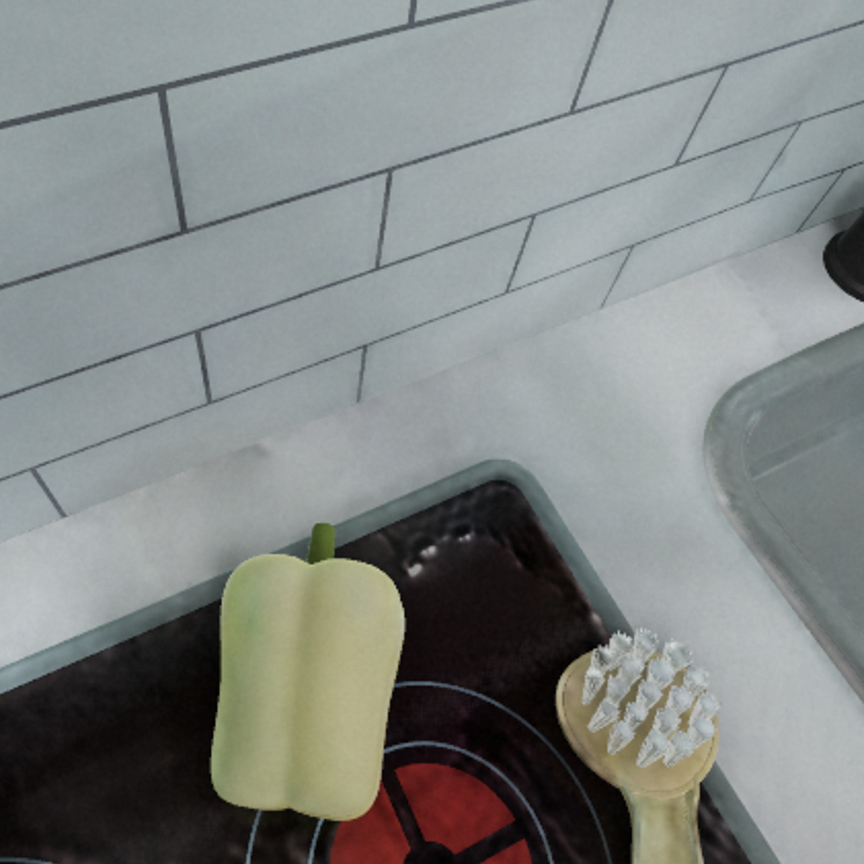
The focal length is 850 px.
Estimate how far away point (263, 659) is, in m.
0.20
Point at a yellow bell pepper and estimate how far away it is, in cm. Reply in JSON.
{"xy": [280, 721], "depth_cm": 18.9}
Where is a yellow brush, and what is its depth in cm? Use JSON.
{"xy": [635, 709], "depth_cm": 20.7}
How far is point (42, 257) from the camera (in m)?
0.17
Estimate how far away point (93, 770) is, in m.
0.21
